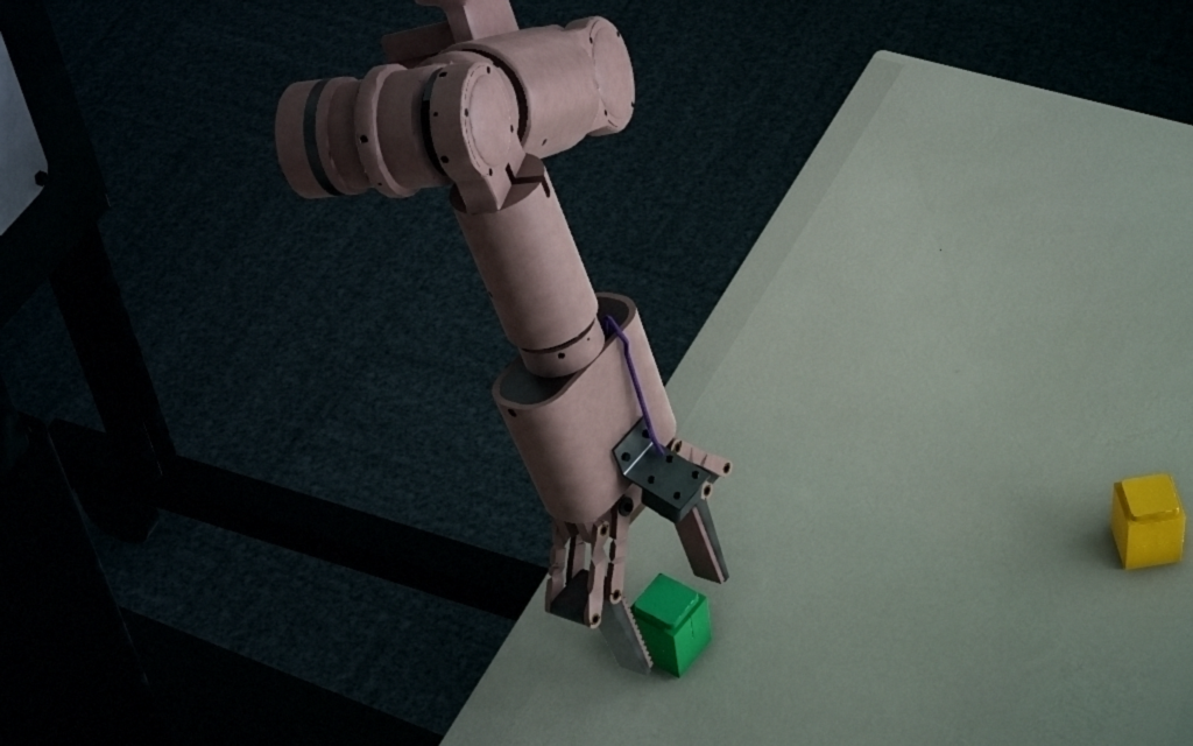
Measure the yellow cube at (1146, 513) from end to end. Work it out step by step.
Physical size ≈ 5.2 cm
Endpoints: (1141, 476), (1155, 565)
Size in pixels = sqrt((1155 - 1141)^2 + (565 - 476)^2) = 90 px
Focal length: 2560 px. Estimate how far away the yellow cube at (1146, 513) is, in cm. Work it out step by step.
Depth = focal length * physical size / size in pixels = 2560 * 5.2 / 90 = 147.9 cm
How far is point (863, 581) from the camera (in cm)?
143.2
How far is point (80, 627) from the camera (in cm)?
151.1
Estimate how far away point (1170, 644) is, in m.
1.383
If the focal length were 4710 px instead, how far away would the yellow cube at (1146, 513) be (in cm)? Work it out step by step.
Depth = focal length * physical size / size in pixels = 4710 * 5.2 / 90 = 272.1 cm
